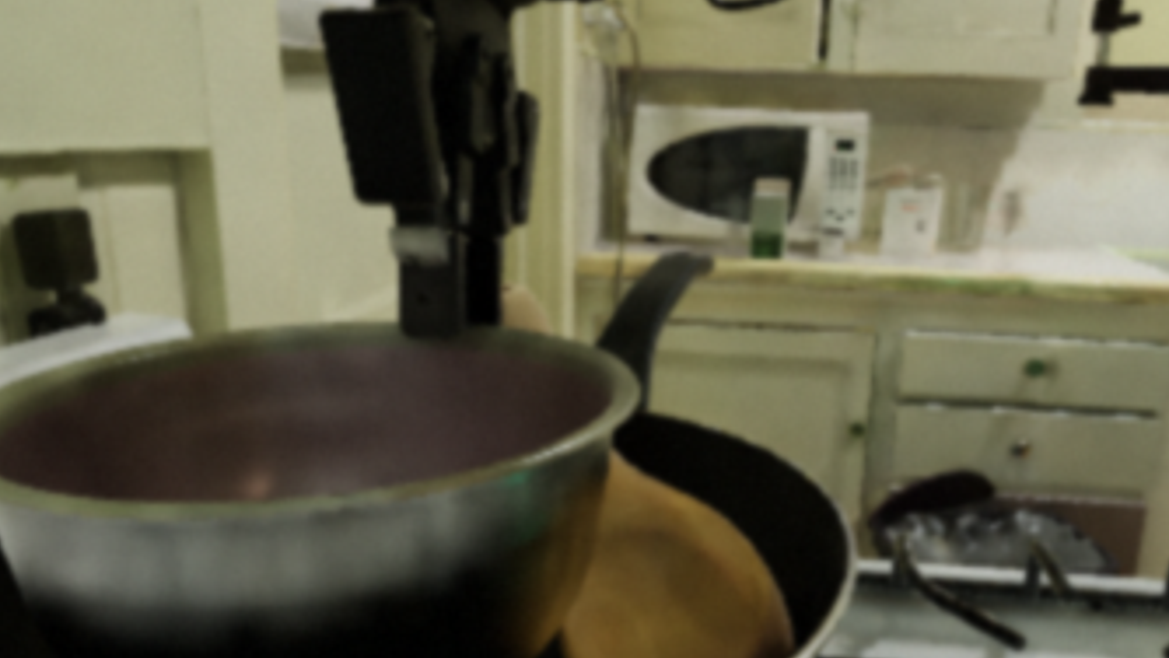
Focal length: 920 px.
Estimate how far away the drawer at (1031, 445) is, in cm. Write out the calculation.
True size ≈ 45.1 cm
Opposite edges: (893, 437), (1154, 453)
Apparent size = √((1154 − 893)² + (453 − 437)²) = 261 px
Distance = focal length × true size / apparent size = 920 × 45.1 / 261 = 159.0 cm
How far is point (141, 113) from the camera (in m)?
0.47
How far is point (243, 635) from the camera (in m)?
0.20
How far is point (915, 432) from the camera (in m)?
1.63
